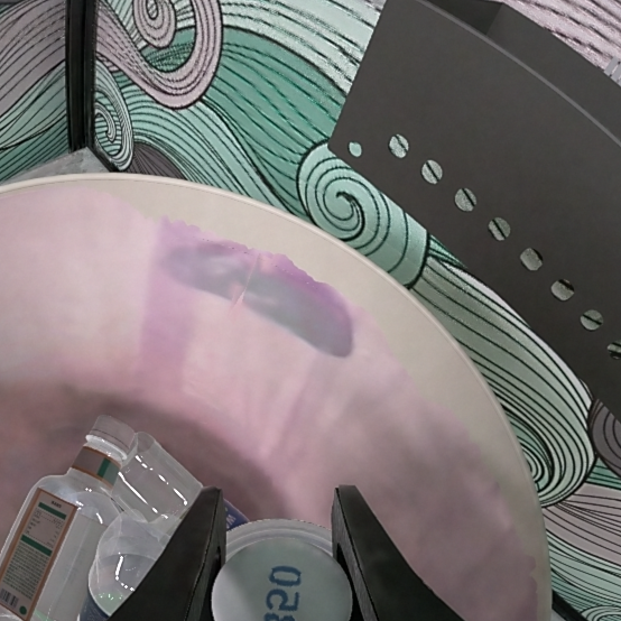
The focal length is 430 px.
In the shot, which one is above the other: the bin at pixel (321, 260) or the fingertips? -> the bin at pixel (321, 260)
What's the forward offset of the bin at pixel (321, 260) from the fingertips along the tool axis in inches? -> 3.5
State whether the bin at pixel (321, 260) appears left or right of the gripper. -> right
